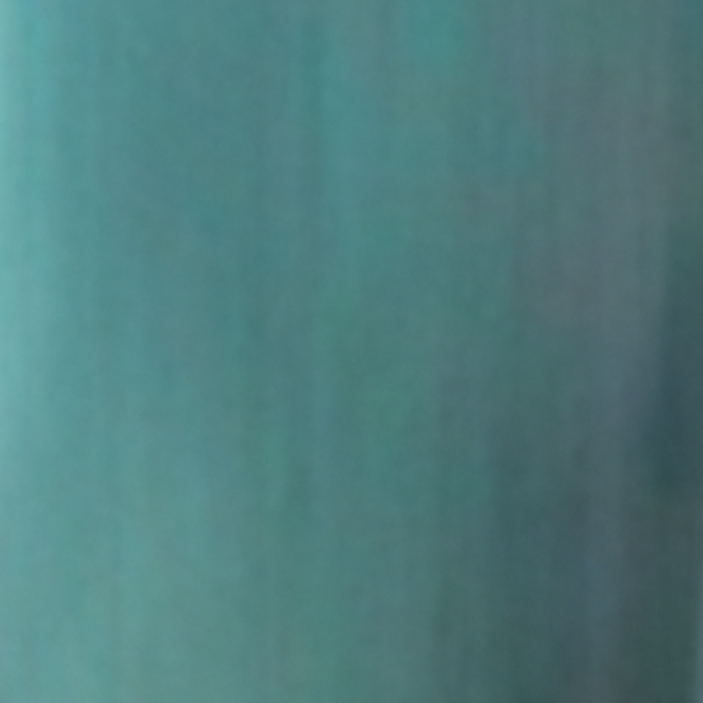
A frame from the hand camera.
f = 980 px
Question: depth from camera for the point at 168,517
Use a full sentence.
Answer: Relative to the camera, the point at 168,517 sits at a depth of 5.8 cm.

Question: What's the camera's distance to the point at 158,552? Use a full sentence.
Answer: The camera sees the point at 158,552 at a depth of 5.9 cm.

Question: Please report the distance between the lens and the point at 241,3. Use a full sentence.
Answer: Measured from the camera, the point at 241,3 is 5.5 cm away.

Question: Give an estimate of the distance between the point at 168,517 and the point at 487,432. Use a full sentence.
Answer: The estimated distance from the point at 487,432 to the point at 168,517 is 1.9 cm.

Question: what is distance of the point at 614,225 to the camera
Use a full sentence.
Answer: The point at 614,225 has a depth from the camera of 5.8 cm.

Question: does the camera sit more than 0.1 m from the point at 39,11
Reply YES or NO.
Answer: NO

